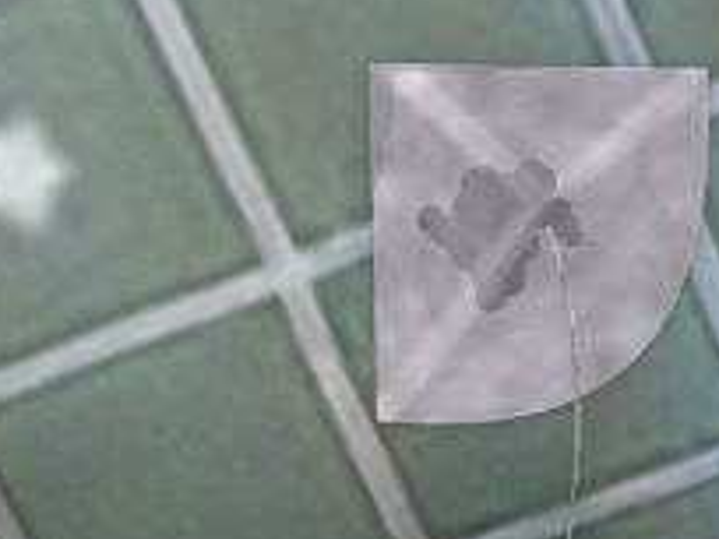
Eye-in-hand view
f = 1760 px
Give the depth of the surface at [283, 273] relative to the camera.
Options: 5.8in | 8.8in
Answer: 8.8in
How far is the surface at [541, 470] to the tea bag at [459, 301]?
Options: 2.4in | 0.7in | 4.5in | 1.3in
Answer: 1.3in
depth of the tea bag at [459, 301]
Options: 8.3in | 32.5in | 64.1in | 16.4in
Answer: 8.3in
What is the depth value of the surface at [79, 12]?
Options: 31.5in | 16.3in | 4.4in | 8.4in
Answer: 8.4in
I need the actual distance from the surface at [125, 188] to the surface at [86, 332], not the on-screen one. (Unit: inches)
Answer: 0.8in.
